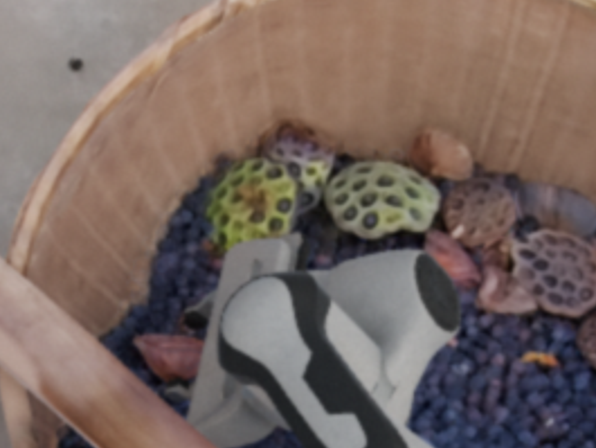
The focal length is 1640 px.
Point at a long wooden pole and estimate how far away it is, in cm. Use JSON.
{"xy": [59, 372], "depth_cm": 125.6}
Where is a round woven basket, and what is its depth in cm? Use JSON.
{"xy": [540, 41], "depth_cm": 151.6}
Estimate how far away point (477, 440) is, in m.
1.508
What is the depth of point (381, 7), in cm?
152.6
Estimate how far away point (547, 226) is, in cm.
162.8
